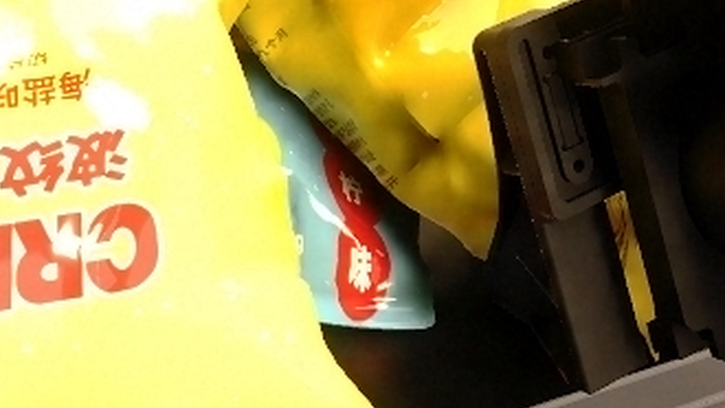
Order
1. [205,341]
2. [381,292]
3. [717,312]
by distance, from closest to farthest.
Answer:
[205,341], [717,312], [381,292]

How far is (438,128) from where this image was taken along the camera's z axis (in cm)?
37.8

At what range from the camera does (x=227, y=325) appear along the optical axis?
11.47 inches

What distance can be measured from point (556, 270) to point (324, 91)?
10.7 cm

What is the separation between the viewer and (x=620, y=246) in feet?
1.27

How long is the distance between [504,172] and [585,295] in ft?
0.13

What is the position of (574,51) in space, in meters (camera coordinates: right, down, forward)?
(0.050, -0.036, 0.292)

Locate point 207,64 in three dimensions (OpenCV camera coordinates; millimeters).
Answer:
(-37, -34, 294)

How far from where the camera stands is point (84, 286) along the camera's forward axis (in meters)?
0.27

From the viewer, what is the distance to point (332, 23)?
1.232 ft

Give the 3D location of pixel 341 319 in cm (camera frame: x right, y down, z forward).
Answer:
(-0.7, 3.7, 39.7)

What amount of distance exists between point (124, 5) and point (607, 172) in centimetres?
12.8

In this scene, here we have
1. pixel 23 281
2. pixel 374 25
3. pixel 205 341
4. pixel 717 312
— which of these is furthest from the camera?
pixel 374 25

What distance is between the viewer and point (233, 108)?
0.983 ft

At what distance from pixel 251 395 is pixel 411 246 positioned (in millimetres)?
130

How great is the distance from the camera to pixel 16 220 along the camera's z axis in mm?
265

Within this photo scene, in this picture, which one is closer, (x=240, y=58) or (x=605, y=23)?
(x=605, y=23)

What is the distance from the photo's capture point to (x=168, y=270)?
0.928 ft

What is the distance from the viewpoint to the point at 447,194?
1.255 ft

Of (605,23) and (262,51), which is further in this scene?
(262,51)

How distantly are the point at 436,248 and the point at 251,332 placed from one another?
0.17m

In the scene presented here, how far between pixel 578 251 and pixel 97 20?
0.444 ft

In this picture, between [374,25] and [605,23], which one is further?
[374,25]
